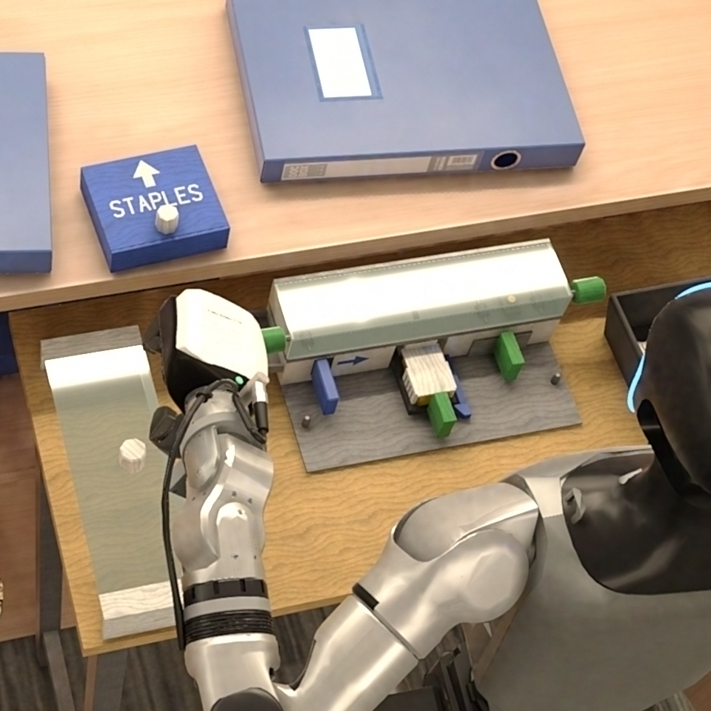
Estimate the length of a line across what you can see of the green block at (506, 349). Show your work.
Physical span ≈ 4.4 cm
Endpoints: (483, 337), (522, 357)
Span in the image = √((522 − 483)² + (357 − 337)²) = 44 px
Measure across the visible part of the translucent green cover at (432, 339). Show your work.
Physical span ≈ 18.3 cm
Endpoints: (418, 257), (451, 447)
Span in the image = √((451 − 418)² + (447 − 257)²) = 193 px
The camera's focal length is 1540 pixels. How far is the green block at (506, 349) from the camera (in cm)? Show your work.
Depth = focal length × physical span ÷ span in the image = 1540 × 4.4 ÷ 44 = 154.0 cm
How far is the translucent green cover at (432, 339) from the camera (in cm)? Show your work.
Depth = focal length × physical span ÷ span in the image = 1540 × 18.3 ÷ 193 = 146.0 cm
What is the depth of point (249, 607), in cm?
105.8
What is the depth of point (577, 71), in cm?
158.4
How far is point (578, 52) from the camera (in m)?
1.60
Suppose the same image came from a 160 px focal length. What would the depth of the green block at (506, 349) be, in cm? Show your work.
Depth = focal length × physical span ÷ span in the image = 160 × 4.4 ÷ 44 = 16.0 cm
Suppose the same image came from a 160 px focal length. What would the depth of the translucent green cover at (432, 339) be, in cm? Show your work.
Depth = focal length × physical span ÷ span in the image = 160 × 18.3 ÷ 193 = 15.2 cm
